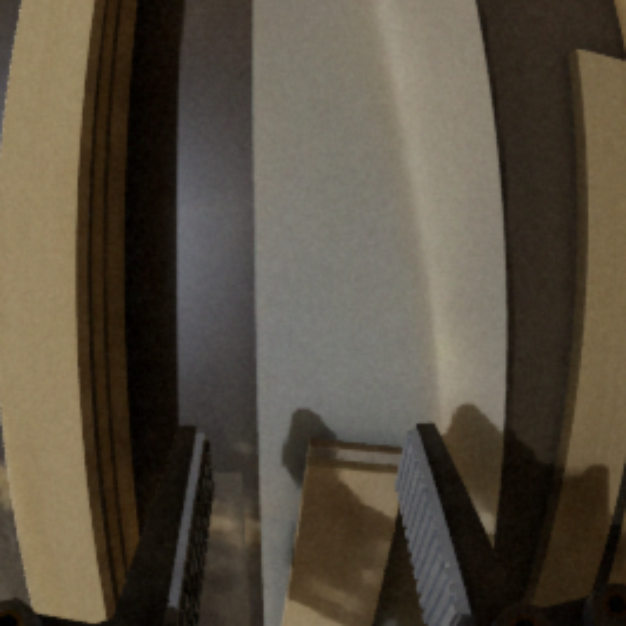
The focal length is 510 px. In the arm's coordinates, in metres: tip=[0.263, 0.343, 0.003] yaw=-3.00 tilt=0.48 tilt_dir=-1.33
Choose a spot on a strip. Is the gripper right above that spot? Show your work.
Strip: at (610, 175)
Where the gripper would land: (306, 413)
Error right in the image ≈ 0.131 m
Error up in the image ≈ 0.092 m
Image right, in the arm's axes = (cos(yaw), sin(yaw)) = (cos(-3.00), sin(-3.00)) = (-0.990, -0.141)
Image up, in the arm's axes = (-sin(yaw), cos(yaw)) = (0.141, -0.990)
Move = error right × image right + error up × image up = 0.131 × (-0.990, -0.141) + 0.092 × (0.141, -0.990) = (-0.117, -0.110) m
New position = tip + move = (0.263, 0.343) + (-0.117, -0.110) = (0.146, 0.233) m
Distance to move = √((-0.117)² + (-0.110)²) = 0.161 m
Lined up (within 0.02 m)? 0.161 ≥ 0.02, so no
